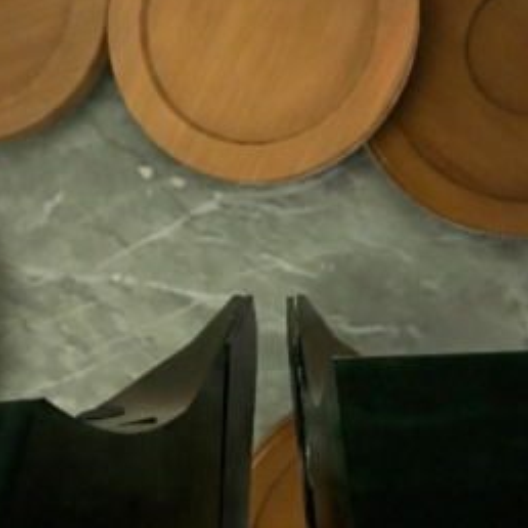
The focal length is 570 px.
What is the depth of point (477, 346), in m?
0.187
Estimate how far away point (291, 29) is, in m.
0.161
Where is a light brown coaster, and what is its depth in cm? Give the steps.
Position in the image: (271, 13)
Opposite edges: (108, 16), (419, 16)
Size in the image = 419 - 108 = 311 px
Actual size ≈ 9.0 cm
Depth = focal length × actual size / size in the image = 570 × 9.0 / 311 = 16.5 cm
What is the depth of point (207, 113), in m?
0.167
